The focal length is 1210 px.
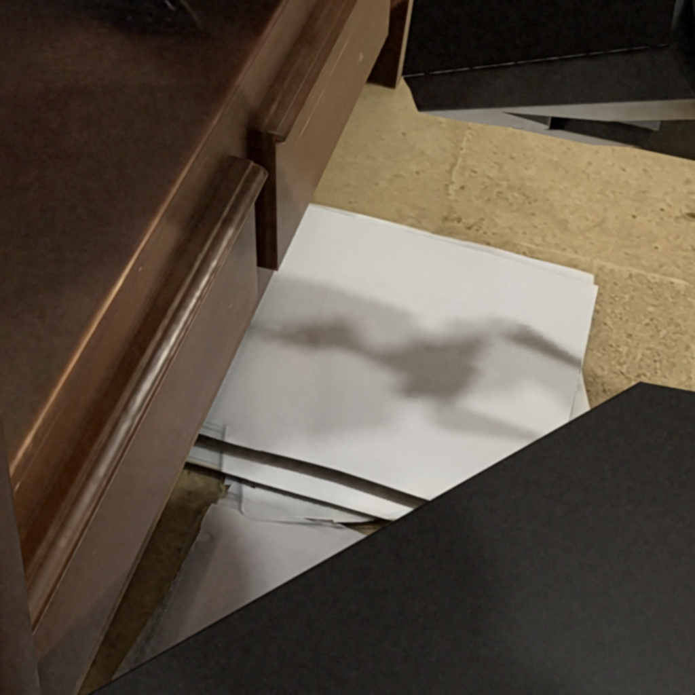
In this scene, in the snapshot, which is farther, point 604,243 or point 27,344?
point 604,243

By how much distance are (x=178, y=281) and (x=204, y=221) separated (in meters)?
0.069

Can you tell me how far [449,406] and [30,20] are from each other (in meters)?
0.512

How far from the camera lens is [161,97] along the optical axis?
0.981 metres

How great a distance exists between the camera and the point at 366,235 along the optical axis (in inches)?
51.23

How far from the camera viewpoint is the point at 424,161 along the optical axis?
144.6 cm

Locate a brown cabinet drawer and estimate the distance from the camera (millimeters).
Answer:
[170, 401], 926 millimeters

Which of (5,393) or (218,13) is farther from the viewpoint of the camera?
(218,13)

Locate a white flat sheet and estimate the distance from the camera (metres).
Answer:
[284, 518], 1.077 metres

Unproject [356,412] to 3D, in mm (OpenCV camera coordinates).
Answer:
(9, 61, 1130)

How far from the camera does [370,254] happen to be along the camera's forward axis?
128.0 cm

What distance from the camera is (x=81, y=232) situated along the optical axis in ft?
2.852

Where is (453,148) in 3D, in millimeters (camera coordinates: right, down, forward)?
(128, -241, 1468)

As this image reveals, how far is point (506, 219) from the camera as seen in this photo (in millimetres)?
1390

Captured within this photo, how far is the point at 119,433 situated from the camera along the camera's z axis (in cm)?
81.4

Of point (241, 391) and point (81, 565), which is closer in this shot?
point (81, 565)

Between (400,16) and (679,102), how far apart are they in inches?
37.27

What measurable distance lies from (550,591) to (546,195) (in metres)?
0.750

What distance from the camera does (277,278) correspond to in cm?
124.4
